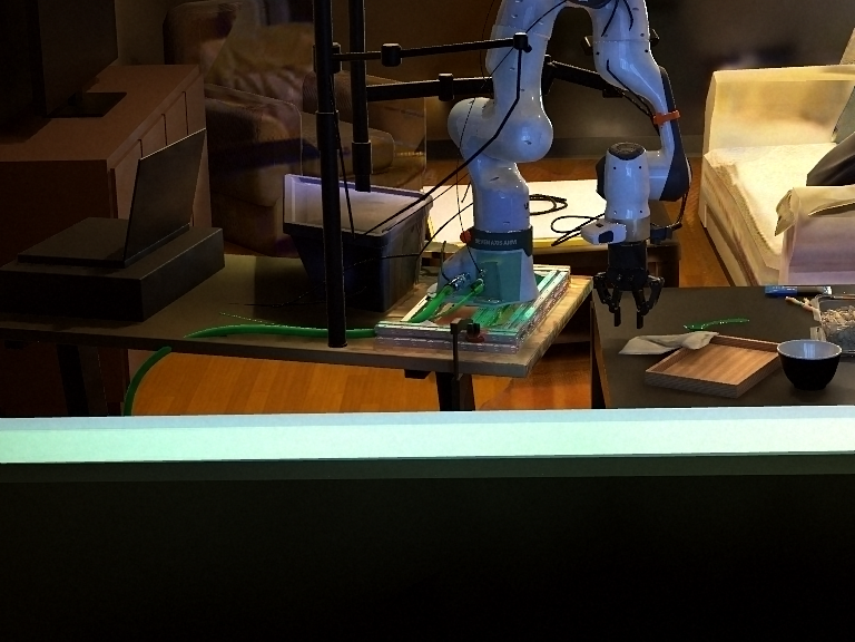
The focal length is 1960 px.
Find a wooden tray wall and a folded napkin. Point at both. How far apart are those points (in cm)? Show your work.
Wooden tray wall: pixel (772, 363), depth ≈ 364.5 cm
Folded napkin: pixel (641, 344), depth ≈ 380.4 cm
Offset across the image ≈ 22.7 cm
Depth offset = 380.4 − 364.5 = 15.9 cm
Straight-line distance = √(offset across the image² + depth offset²) = √(22.7² + 15.9²) = 27.7 cm
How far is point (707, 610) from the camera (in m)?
2.576
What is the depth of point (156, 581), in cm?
259.5
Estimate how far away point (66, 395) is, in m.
4.198
